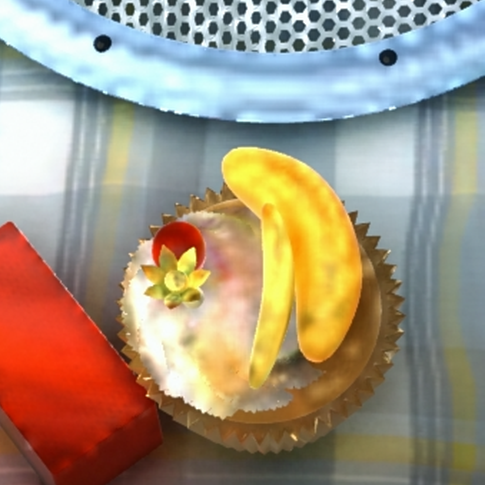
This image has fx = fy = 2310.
which is deeper the cupcake near column 256, row 346 or the blue racket near column 153, row 63
Answer: blue racket
What's the as-the-crow-flies distance from the blue racket near column 153, row 63 to the cupcake near column 256, row 346? Give it in metres. Leave out the unit.
Answer: 0.110
Work out how far the red rectangular block near column 27, row 362 is from the camera's viewpoint. Give it in metres. Leave out the unit.
Answer: 0.543
how wide the cupcake near column 256, row 346 is? Give it in metres. Leave out the unit.
Answer: 0.067
